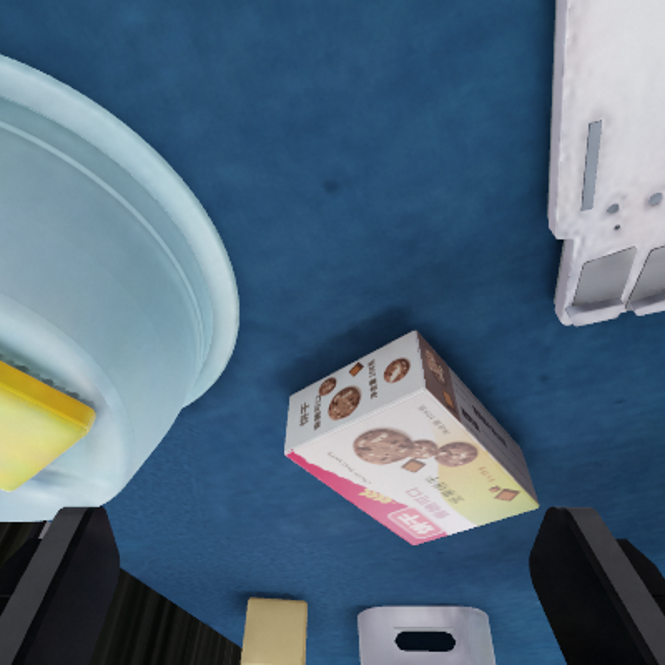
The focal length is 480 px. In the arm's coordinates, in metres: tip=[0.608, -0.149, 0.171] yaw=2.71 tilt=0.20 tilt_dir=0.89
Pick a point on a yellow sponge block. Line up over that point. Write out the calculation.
Yellow sponge block: at (5, 421)
Going straight down, the gripper lands at: (330, 178)
Gap right in the image ≈ -0.118 m
Gap up in the image ≈ -0.049 m
Image right, in the arm's axes = (cos(yaw), sin(yaw)) = (cos(2.71), sin(2.71)) = (-0.908, 0.418)
Image up, in the arm's axes = (-sin(yaw), cos(yaw)) = (-0.418, -0.908)
Move = gap right × image right + gap up × image up = -0.118 × (-0.908, 0.418) + (-0.049) × (-0.418, -0.908) = (0.128, -0.005) m
Target = tip + move = (0.608, -0.149) + (0.128, -0.005) = (0.736, -0.154) m
Length of the move = √(0.128² + (-0.005)²) = 0.128 m
Lined up before the move (within 0.02 m)? 0.128 ≥ 0.02, so no
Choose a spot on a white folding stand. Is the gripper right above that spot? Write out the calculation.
White folding stand: at (639, 73)
Going straight down, the gripper lands at: (330, 178)
Gap right in the image ≈ 0.111 m
Gap up in the image ≈ 0.050 m
Image right, in the arm's axes = (cos(yaw), sin(yaw)) = (cos(2.71), sin(2.71)) = (-0.908, 0.418)
Image up, in the arm's axes = (-sin(yaw), cos(yaw)) = (-0.418, -0.908)
Move = gap right × image right + gap up × image up = 0.111 × (-0.908, 0.418) + 0.050 × (-0.418, -0.908) = (-0.122, 0.001) m
Target = tip + move = (0.608, -0.149) + (-0.122, 0.001) = (0.486, -0.148) m
Length of the move = √((-0.122)² + 0.001²) = 0.122 m
Lined up (within 0.02 m)? 0.122 ≥ 0.02, so no
